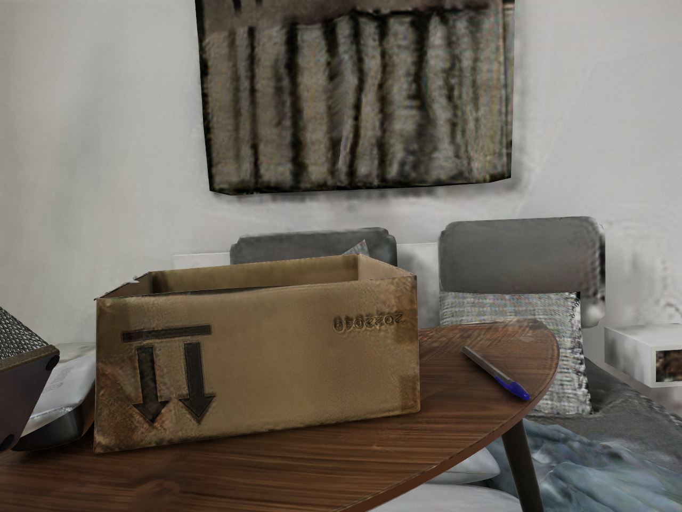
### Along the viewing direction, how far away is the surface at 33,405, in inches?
12.2 inches.

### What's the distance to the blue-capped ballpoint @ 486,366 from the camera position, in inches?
19.3 inches.

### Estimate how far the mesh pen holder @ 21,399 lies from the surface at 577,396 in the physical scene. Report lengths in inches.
63.1 inches.

